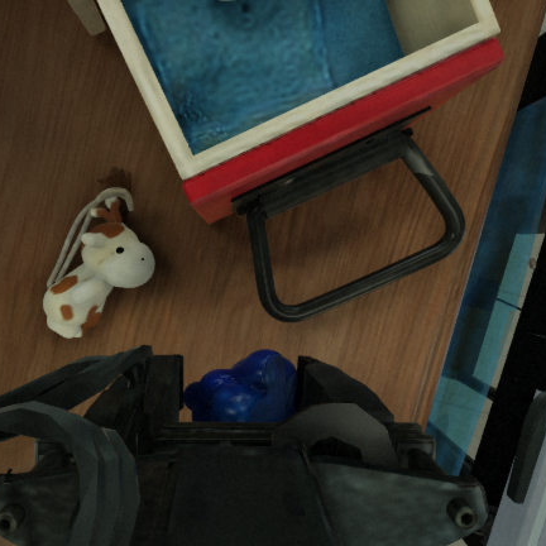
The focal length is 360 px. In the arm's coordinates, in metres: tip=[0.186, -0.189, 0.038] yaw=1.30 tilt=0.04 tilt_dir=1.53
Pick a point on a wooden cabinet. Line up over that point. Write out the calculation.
Wooden cabinet: at (92, 24)
Going straight down, the gripper lands at: (237, 338)
Gap right in the picture ≈ -0.072 m
Gap up in the picture ≈ 0.163 m
Picture right, in the arm's axes = (cos(yaw), sin(yaw)) = (cos(1.30), sin(1.30)) = (0.267, 0.964)
Picture up, in the arm's axes = (-sin(yaw), cos(yaw)) = (-0.964, 0.267)
Move = gap right * picture right + gap up * picture up = -0.072 * (0.267, 0.964) + 0.163 * (-0.964, 0.267) = (-0.176, -0.026) m
New position = tip + move = (0.186, -0.189) + (-0.176, -0.026) = (0.010, -0.215) m
Length of the move = sqrt((-0.176)^2 + (-0.026)^2) = 0.178 m
Already lined up (within 0.02 m)? 0.178 >= 0.02, so no
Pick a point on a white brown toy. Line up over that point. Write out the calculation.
White brown toy: at (71, 310)
Going straight down, the gripper lands at: (237, 338)
Gap right in the picture ≈ -0.082 m
Gap up in the picture ≈ 0.021 m
Picture right, in the arm's axes = (cos(yaw), sin(yaw)) = (cos(1.30), sin(1.30)) = (0.267, 0.964)
Picture up, in the arm's axes = (-sin(yaw), cos(yaw)) = (-0.964, 0.267)
Move = gap right * picture right + gap up * picture up = -0.082 * (0.267, 0.964) + 0.021 * (-0.964, 0.267) = (-0.042, -0.073) m
New position = tip + move = (0.186, -0.189) + (-0.042, -0.073) = (0.144, -0.262) m
Length of the move = sqrt((-0.042)^2 + (-0.073)^2) = 0.084 m
Already lined up (within 0.02 m)? 0.084 >= 0.02, so no
